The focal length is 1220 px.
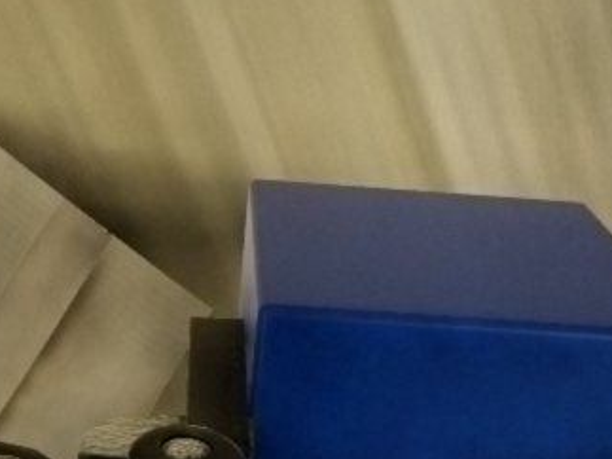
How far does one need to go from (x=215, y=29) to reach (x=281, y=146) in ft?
0.083

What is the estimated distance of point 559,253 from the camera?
0.159 meters

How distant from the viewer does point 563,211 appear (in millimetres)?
177

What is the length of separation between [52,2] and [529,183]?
9.7 centimetres

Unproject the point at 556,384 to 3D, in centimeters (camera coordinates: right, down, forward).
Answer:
(2.8, 1.7, 13.6)

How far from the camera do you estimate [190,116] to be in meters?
0.230

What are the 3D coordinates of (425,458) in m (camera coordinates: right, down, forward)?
(0.014, 0.026, 0.138)

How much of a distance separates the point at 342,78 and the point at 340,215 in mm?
70

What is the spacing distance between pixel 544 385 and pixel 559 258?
0.083 ft

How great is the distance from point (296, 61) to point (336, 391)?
10.6 cm

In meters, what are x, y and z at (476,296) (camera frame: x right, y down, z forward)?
(0.020, 0.008, 0.140)

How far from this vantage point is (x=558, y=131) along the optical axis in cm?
23.7

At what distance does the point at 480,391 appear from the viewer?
136 mm

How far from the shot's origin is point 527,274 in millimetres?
150

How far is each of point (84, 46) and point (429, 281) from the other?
10.5cm

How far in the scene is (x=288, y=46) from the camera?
0.228 m

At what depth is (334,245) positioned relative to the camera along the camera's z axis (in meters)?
0.153

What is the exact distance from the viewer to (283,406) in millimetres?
135
